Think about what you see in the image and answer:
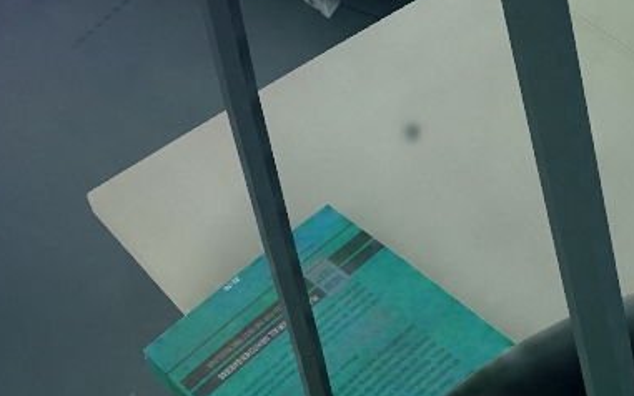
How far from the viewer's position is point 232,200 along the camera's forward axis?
1.051 metres

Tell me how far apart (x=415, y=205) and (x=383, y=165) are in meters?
0.049

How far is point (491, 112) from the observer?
1.078 metres

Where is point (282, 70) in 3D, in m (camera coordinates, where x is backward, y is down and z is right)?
(-2.281, -0.210, -0.058)

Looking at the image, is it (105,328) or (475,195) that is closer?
(475,195)

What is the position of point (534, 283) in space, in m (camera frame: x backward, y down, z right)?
(-0.959, 0.059, 0.150)

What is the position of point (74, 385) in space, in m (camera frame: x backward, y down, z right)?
(-1.902, 0.257, -0.334)

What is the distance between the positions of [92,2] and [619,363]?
2.389m

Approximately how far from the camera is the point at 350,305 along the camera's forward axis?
2.979 ft

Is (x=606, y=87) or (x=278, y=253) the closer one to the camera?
(x=278, y=253)

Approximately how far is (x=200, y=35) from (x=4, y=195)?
44.7cm

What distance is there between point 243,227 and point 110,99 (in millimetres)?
1305

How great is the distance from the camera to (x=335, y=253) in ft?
3.080

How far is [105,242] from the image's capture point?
2.075 m

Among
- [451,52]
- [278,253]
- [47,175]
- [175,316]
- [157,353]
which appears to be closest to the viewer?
[278,253]

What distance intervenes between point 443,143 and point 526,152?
6.4 centimetres

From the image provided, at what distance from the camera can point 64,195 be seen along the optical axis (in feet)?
7.064

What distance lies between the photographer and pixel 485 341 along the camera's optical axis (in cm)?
87.0

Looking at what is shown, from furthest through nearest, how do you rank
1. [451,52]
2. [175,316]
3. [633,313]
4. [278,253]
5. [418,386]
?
[175,316]
[451,52]
[418,386]
[633,313]
[278,253]

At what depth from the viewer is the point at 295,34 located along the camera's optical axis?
2.339 metres

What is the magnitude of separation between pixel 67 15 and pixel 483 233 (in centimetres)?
160.5

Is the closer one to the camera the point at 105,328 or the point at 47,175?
the point at 105,328

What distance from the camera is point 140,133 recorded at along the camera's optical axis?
2.224 metres
